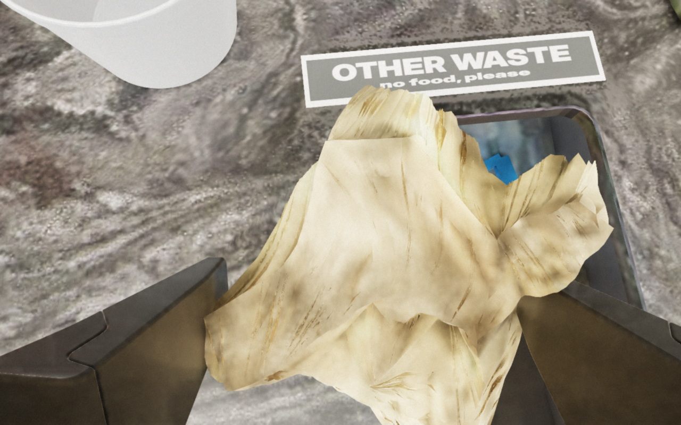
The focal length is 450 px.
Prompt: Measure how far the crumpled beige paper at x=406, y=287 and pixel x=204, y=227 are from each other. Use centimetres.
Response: About 18 centimeters

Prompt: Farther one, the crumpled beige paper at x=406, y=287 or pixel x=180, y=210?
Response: Pixel x=180, y=210

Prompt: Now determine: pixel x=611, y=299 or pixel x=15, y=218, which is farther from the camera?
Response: Pixel x=15, y=218

